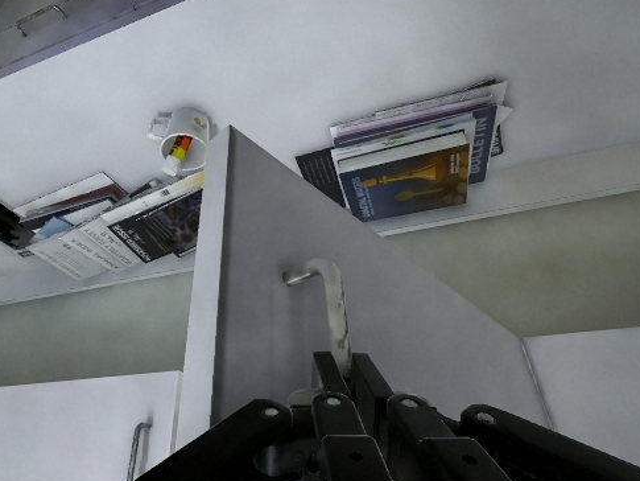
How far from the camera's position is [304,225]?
8.90 inches

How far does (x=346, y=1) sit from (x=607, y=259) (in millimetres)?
675

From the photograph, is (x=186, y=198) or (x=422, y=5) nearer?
(x=422, y=5)

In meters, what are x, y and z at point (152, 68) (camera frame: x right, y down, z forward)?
(-0.301, -0.305, 0.672)

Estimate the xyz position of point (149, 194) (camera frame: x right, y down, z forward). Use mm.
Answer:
(-397, -105, 870)

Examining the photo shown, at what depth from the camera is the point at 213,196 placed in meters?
0.19

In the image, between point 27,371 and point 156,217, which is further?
point 27,371

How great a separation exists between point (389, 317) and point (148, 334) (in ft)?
2.95

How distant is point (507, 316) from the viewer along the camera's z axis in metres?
0.85

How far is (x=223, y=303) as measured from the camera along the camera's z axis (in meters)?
0.15

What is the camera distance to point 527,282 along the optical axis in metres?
0.88

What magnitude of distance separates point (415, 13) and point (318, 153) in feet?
1.01

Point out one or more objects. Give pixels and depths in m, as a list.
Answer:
- thick book [420,169]: 0.845 m

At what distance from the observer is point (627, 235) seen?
89.2cm

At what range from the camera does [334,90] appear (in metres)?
0.77

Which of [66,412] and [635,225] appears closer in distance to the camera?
[66,412]

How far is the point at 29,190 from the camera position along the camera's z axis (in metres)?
0.88

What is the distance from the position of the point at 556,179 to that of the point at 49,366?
1.33m
